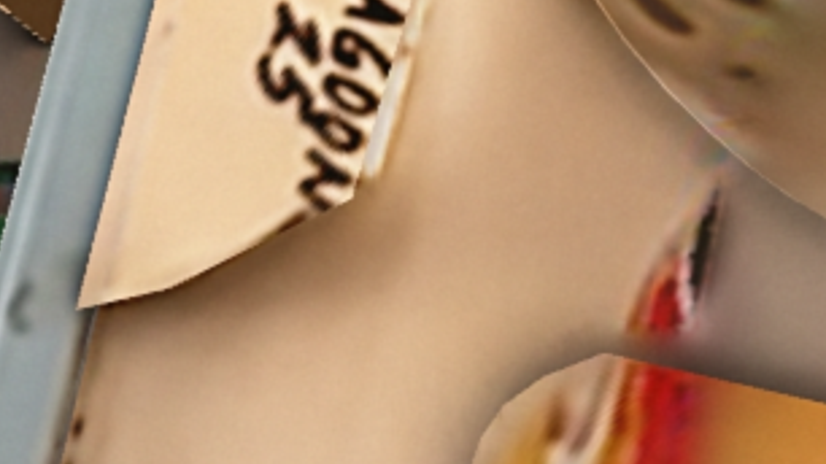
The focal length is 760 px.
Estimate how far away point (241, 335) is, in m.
0.15
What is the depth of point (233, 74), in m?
0.14
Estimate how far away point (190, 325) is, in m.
0.15
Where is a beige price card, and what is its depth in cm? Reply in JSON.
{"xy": [230, 39], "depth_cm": 14.5}
